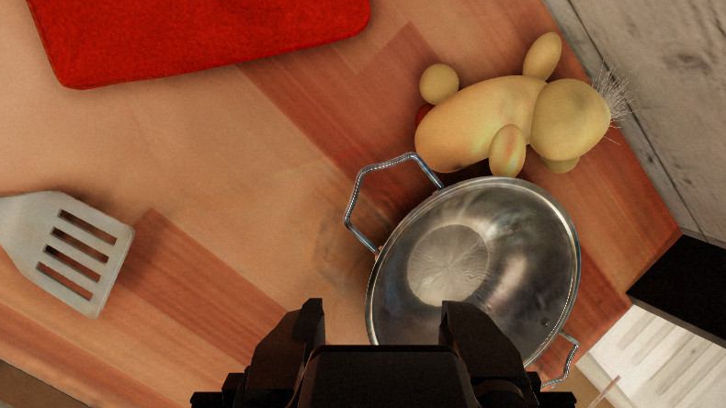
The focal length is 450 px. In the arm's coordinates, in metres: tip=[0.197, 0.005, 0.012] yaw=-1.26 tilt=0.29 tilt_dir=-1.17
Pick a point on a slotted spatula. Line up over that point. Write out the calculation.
Slotted spatula: pixel (4, 222)
Going straight down, the gripper lands at: (370, 304)
Offset right in the picture ≈ -0.119 m
Offset up in the picture ≈ 0.035 m
Picture right, in the arm's axes = (cos(yaw), sin(yaw)) = (cos(-1.26), sin(-1.26)) = (0.306, -0.952)
Picture up, in the arm's axes = (-sin(yaw), cos(yaw)) = (0.952, 0.306)
Move = offset right × picture right + offset up × picture up = -0.119 × (0.306, -0.952) + 0.035 × (0.952, 0.306) = (-0.003, 0.124) m
Target = tip + move = (0.197, 0.005) + (-0.003, 0.124) = (0.194, 0.129) m
Length of the move = √((-0.003)² + 0.124²) = 0.124 m
Lined up before moving (within 0.02 m)? 0.124 ≥ 0.02, so no
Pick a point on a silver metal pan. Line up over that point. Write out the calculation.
Silver metal pan: pixel (511, 252)
Going straight down, the gripper lands at: (370, 304)
Offset right in the picture ≈ 0.076 m
Offset up in the picture ≈ 0.003 m
Picture right, in the arm's axes = (cos(yaw), sin(yaw)) = (cos(-1.26), sin(-1.26)) = (0.306, -0.952)
Picture up, in the arm's axes = (-sin(yaw), cos(yaw)) = (0.952, 0.306)
Move = offset right × picture right + offset up × picture up = 0.076 × (0.306, -0.952) + 0.003 × (0.952, 0.306) = (0.026, -0.071) m
Target = tip + move = (0.197, 0.005) + (0.026, -0.071) = (0.223, -0.066) m
Length of the move = √(0.026² + (-0.071)²) = 0.076 m
Lined up before moving (within 0.02 m)? 0.076 ≥ 0.02, so no
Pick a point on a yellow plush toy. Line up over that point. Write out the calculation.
Yellow plush toy: pixel (487, 124)
Going straight down, the gripper lands at: (370, 304)
Offset right in the picture ≈ 0.050 m
Offset up in the picture ≈ 0.064 m
Picture right, in the arm's axes = (cos(yaw), sin(yaw)) = (cos(-1.26), sin(-1.26)) = (0.306, -0.952)
Picture up, in the arm's axes = (-sin(yaw), cos(yaw)) = (0.952, 0.306)
Move = offset right × picture right + offset up × picture up = 0.050 × (0.306, -0.952) + 0.064 × (0.952, 0.306) = (0.076, -0.028) m
Target = tip + move = (0.197, 0.005) + (0.076, -0.028) = (0.273, -0.023) m
Length of the move = √(0.076² + (-0.028)²) = 0.081 m
Lined up before moving (within 0.02 m)? 0.081 ≥ 0.02, so no
